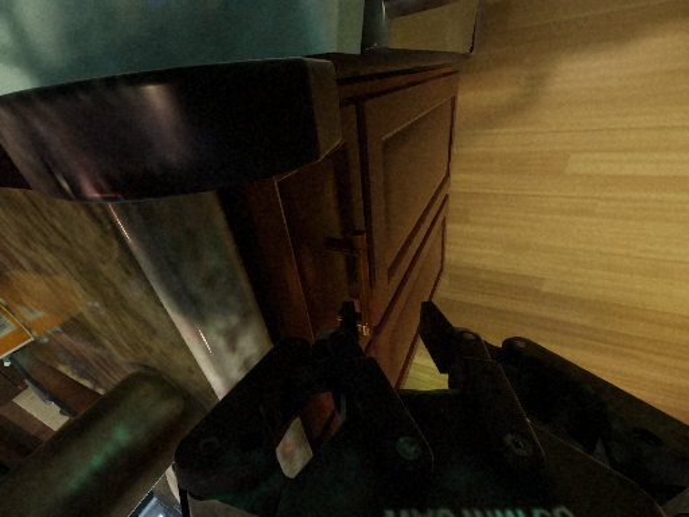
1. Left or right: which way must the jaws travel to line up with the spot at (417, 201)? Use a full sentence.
In the photo, the spot at (417, 201) is found to the right of the gripper.
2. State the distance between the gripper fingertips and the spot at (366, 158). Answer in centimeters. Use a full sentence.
Measured from the fingertips, the spot at (366, 158) is 17.2cm away.
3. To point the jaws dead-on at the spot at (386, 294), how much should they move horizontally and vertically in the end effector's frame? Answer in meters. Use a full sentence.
The in-plane displacement from the gripper axis to the spot at (386, 294) amounts to 0.042m to the right and 0.075m down.
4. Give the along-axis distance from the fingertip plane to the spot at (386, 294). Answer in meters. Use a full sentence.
Along the gripper's pointing direction, the spot at (386, 294) lies ahead of the fingertips by 0.227m.
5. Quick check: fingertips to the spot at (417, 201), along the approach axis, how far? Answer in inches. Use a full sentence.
In the gripper's forward direction, the gap from the tips to the spot at (417, 201) measures 13.7in.
